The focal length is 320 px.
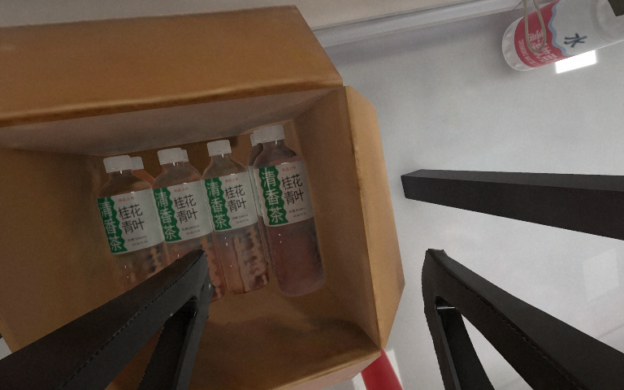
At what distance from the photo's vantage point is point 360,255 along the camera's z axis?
268 mm

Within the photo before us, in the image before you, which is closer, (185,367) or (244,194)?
(185,367)

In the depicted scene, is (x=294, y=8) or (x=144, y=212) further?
(x=144, y=212)

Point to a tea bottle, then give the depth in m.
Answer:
(236, 197), 0.406 m

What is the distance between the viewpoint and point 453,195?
472 mm

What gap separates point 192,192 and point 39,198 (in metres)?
0.148

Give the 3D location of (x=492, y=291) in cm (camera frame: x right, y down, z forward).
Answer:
(4.0, 2.1, 7.1)

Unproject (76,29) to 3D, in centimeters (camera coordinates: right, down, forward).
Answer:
(-17.5, -12.3, 23.9)

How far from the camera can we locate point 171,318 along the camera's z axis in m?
0.089

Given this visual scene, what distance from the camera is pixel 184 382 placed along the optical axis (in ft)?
0.272

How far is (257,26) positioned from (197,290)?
0.746 ft

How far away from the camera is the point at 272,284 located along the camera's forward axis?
18.44 inches

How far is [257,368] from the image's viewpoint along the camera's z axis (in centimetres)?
28.7

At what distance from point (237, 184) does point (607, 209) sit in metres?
0.374

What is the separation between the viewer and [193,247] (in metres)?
0.399

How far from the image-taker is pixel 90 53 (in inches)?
8.54

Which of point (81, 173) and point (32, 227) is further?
point (81, 173)

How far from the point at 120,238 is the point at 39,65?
0.222 metres
